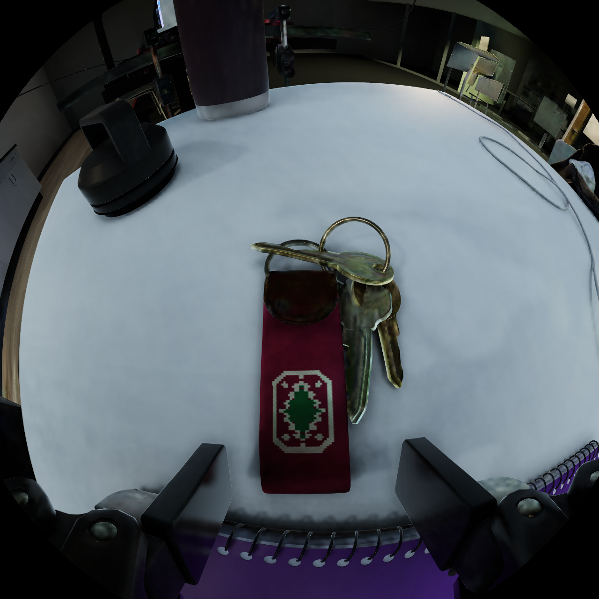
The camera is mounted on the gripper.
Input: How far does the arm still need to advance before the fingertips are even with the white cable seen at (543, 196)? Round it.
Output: About 7 cm
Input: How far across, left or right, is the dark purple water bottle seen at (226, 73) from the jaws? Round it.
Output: Left 7 cm
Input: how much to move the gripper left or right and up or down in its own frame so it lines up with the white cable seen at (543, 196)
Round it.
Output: Right 27 cm, up 17 cm
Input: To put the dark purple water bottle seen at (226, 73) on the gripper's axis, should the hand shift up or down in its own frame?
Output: Up
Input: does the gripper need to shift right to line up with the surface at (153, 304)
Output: No
